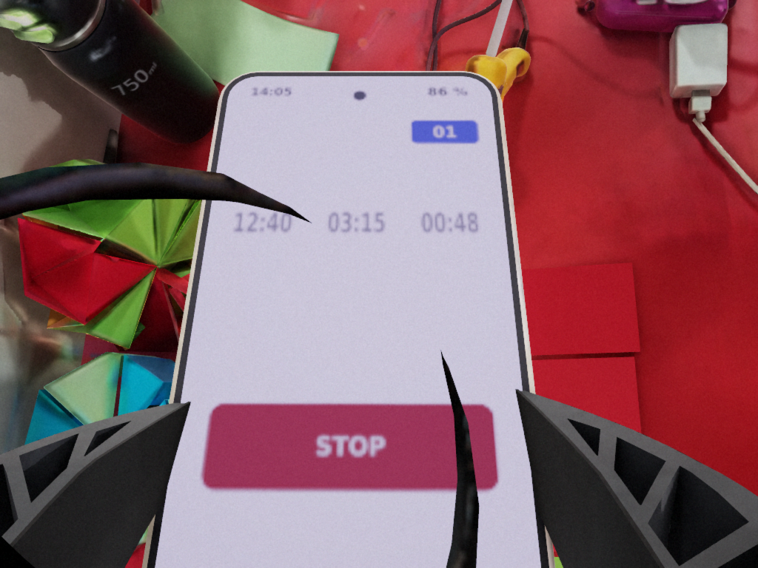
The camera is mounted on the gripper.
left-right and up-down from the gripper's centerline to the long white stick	10.1 cm to the right and 12.7 cm up
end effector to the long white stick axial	39.2 cm
